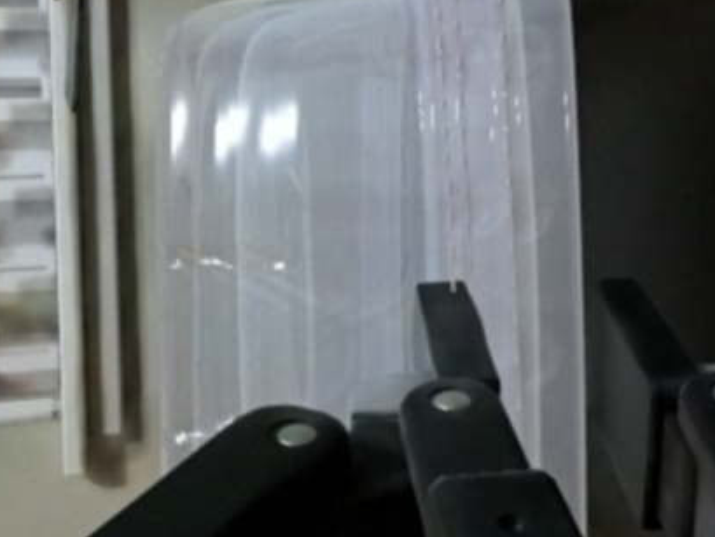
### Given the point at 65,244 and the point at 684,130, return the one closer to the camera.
The point at 684,130.

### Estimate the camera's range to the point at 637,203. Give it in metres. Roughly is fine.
0.26m.

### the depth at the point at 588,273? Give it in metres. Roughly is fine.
0.28m.

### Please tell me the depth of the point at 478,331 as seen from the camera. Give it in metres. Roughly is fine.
0.15m.

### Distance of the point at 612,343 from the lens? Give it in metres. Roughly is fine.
0.15m.

